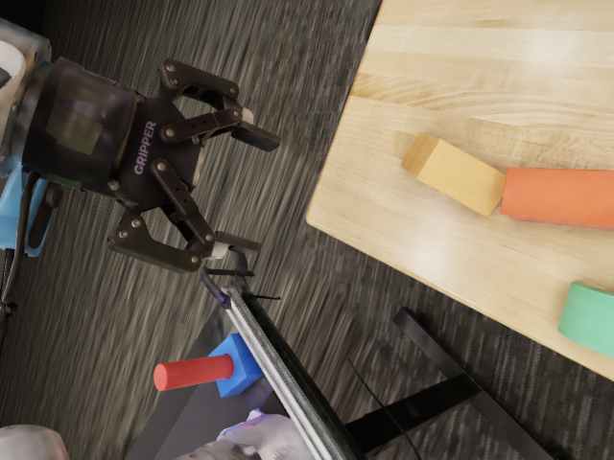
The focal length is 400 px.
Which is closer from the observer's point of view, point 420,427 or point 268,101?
point 420,427

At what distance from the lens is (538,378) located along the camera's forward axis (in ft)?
3.69

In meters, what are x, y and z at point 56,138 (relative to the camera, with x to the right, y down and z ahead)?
(-0.140, -0.051, 0.222)

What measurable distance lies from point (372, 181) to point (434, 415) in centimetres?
71.7

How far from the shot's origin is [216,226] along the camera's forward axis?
2246mm

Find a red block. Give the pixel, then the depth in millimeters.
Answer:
(531, 201), 284 millimeters

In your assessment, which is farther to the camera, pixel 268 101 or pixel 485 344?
pixel 268 101

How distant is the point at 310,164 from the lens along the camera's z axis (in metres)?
1.81

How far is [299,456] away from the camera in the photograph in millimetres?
532

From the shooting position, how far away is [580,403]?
105.5cm

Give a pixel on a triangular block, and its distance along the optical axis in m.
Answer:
(435, 172), 0.328 m

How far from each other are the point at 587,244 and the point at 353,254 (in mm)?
1309

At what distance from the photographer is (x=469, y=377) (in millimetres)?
1174

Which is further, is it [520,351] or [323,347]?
[323,347]

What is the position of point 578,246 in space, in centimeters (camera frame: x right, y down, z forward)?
(20.1, 1.2, 29.4)

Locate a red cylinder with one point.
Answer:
[179,369]

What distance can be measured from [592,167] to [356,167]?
21.4cm

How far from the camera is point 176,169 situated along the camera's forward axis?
0.28 metres

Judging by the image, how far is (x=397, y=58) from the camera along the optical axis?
0.42 metres

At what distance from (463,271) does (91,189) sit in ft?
0.97
